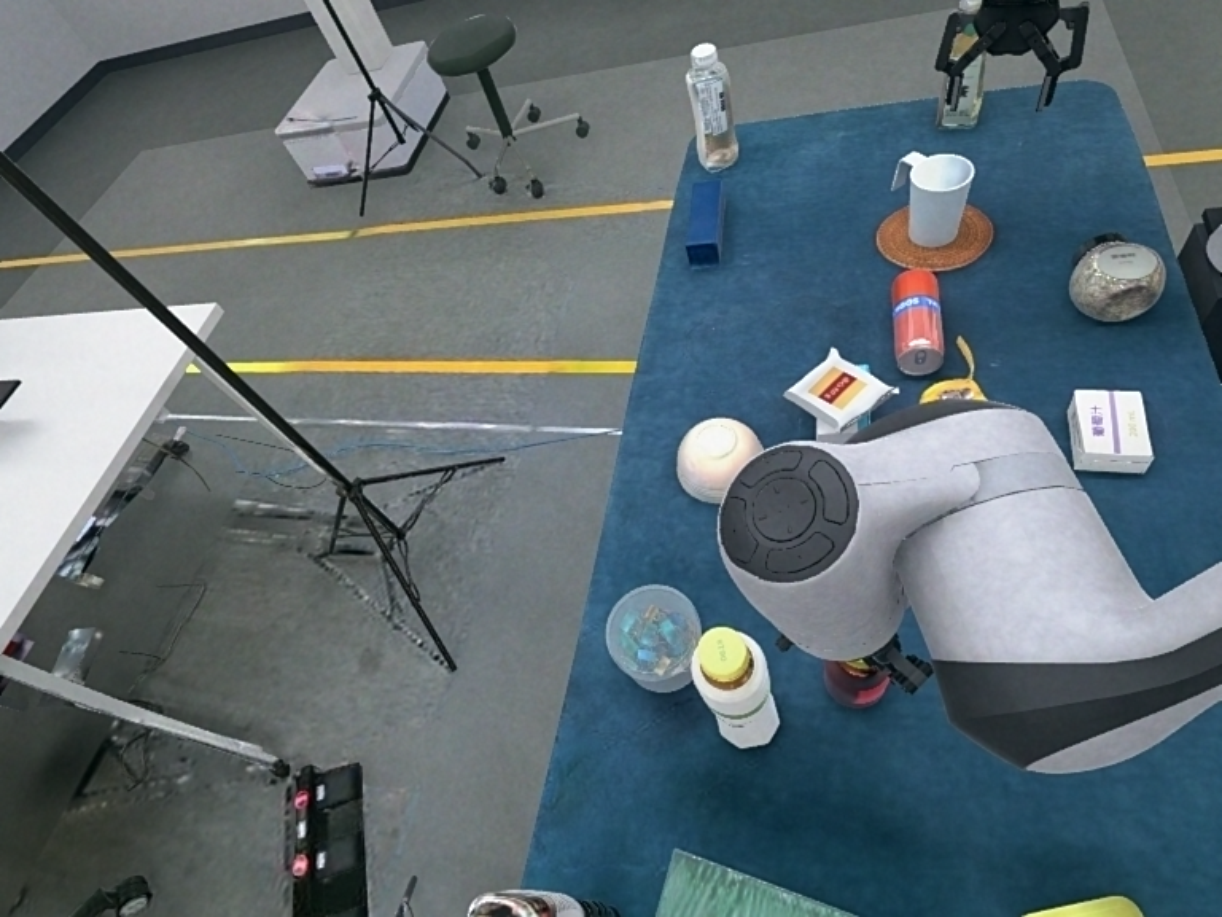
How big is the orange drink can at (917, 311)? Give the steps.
Real size ≈ 14.8 cm
Endpoints: (915, 269), (920, 375)
Size in pixels = sqrt((920 - 915)^2 + (375 - 269)^2) = 106 px
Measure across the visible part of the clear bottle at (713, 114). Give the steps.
Real size ≈ 17.2 cm
Endpoints: (706, 68), (722, 168)
Size in pixels = sqrt((722 - 706)^2 + (168 - 68)^2) = 101 px
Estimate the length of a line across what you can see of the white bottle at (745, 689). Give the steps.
Real size ≈ 5.6 cm
Endpoints: (706, 703), (769, 682)
Size in pixels = sqrt((769 - 706)^2 + (703 - 682)^2) = 66 px
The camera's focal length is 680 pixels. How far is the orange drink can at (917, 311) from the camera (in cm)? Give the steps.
Distance = focal length * real size / size in pixels = 680 * 14.8 / 106 = 94.9 cm
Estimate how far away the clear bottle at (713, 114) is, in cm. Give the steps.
Distance = focal length * real size / size in pixels = 680 * 17.2 / 101 = 115.8 cm
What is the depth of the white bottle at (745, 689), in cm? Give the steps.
Distance = focal length * real size / size in pixels = 680 * 5.6 / 66 = 57.7 cm
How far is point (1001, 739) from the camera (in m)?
0.298
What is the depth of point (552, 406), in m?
2.012
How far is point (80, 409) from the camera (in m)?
1.269
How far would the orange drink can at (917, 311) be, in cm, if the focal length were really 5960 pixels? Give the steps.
Distance = focal length * real size / size in pixels = 5960 * 14.8 / 106 = 832.2 cm
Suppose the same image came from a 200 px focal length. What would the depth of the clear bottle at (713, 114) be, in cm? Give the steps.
Distance = focal length * real size / size in pixels = 200 * 17.2 / 101 = 34.1 cm
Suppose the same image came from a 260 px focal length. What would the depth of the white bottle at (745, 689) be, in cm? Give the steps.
Distance = focal length * real size / size in pixels = 260 * 5.6 / 66 = 22.1 cm
